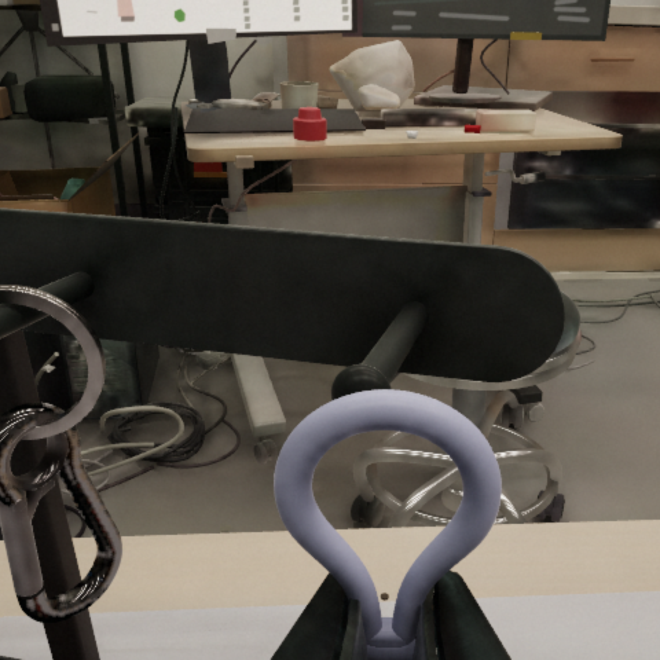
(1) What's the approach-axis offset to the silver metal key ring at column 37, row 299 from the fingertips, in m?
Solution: 0.042 m.
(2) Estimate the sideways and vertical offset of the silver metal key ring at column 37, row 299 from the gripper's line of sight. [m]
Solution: Left 0.059 m and up 0.026 m.
